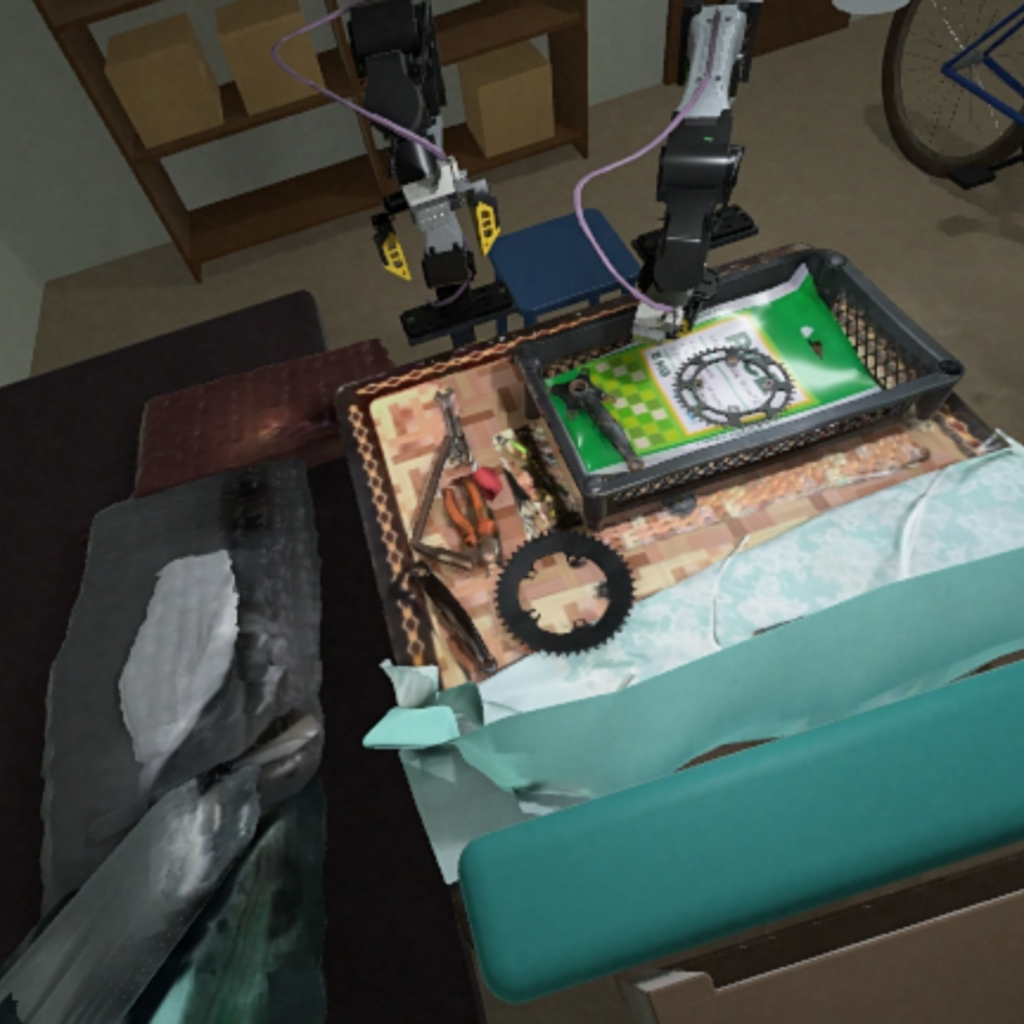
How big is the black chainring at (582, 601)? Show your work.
Real size ≈ 17.5 cm
Opposite edges: (507, 564), (625, 623)
Apparent size = sqrt((625 - 507)^2 + (623 - 564)^2) = 132 px
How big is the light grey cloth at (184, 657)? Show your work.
Real size ≈ 35.0 cm
Opposite edges: (148, 760), (223, 549)
Apparent size = sqrt((223 - 148)^2 + (760 - 549)^2) = 224 px
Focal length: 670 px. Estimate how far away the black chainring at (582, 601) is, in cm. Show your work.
Distance = focal length * real size / apparent size = 670 * 17.5 / 132 = 88.8 cm
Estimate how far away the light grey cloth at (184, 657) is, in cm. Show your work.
Distance = focal length * real size / apparent size = 670 * 35.0 / 224 = 104.7 cm
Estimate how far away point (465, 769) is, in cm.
77.9
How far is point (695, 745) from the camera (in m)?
0.676
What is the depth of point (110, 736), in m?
1.041
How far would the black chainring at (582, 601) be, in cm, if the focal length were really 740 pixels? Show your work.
Distance = focal length * real size / apparent size = 740 * 17.5 / 132 = 98.1 cm
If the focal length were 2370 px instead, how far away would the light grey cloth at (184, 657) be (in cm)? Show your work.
Distance = focal length * real size / apparent size = 2370 * 35.0 / 224 = 370.3 cm
